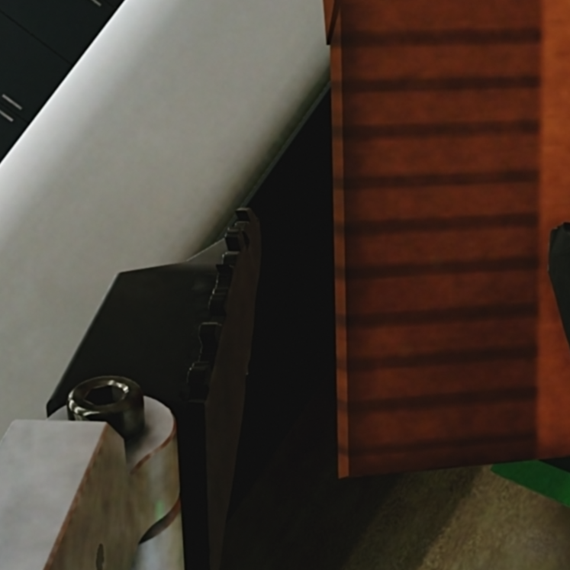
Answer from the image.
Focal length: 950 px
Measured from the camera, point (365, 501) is 43 in away.
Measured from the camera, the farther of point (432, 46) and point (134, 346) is point (432, 46).
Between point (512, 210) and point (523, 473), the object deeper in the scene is point (523, 473).
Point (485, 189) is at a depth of 6 in.
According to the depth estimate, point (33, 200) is 32 in from the camera.
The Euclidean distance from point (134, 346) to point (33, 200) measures 29 in.
